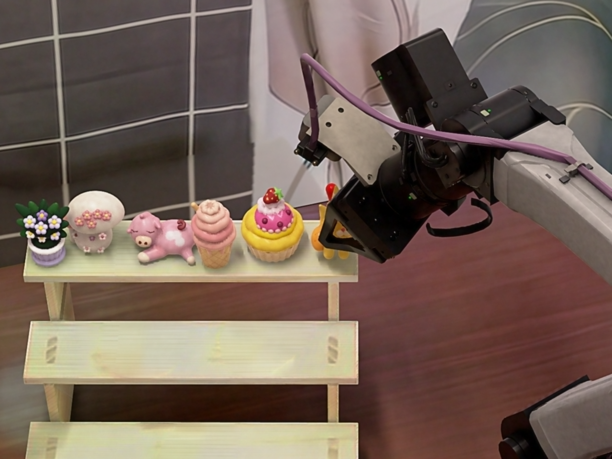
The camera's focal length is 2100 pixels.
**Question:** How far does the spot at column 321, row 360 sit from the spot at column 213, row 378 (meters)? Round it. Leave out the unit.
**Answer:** 0.1

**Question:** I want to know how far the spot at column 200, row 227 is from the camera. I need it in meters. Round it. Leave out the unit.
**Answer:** 1.8

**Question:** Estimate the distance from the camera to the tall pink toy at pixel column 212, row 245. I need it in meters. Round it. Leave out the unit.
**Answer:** 1.8

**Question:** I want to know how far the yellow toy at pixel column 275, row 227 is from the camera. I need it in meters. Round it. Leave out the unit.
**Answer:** 1.8

